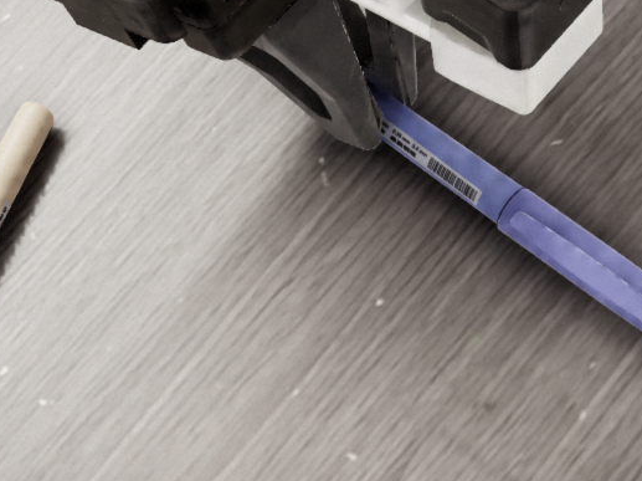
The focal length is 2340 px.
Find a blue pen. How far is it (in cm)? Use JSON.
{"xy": [405, 136], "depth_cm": 62.1}
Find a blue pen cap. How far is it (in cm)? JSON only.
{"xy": [581, 246], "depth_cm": 60.6}
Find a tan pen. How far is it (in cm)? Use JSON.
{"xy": [25, 144], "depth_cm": 63.2}
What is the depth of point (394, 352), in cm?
61.3
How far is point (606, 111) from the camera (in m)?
0.638
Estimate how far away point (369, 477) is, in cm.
59.9
